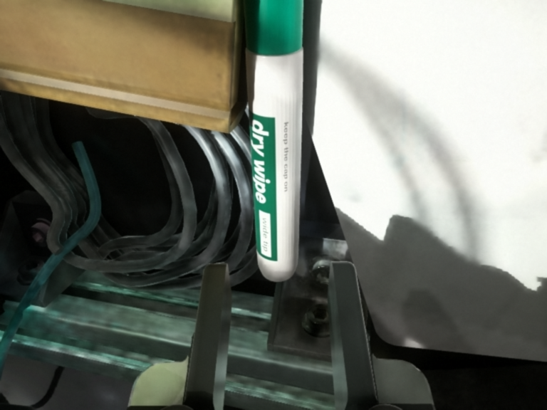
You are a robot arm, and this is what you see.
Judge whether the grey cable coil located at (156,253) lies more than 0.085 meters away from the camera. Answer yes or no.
yes

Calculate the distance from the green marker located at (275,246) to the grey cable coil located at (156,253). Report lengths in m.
0.076 meters

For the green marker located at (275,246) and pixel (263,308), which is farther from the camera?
pixel (263,308)

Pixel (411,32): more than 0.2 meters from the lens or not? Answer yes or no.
no

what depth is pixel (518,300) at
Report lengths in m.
0.138 meters

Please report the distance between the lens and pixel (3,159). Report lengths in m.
0.232 meters

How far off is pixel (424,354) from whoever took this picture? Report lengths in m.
0.216 meters

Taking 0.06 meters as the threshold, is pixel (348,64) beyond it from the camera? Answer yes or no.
yes

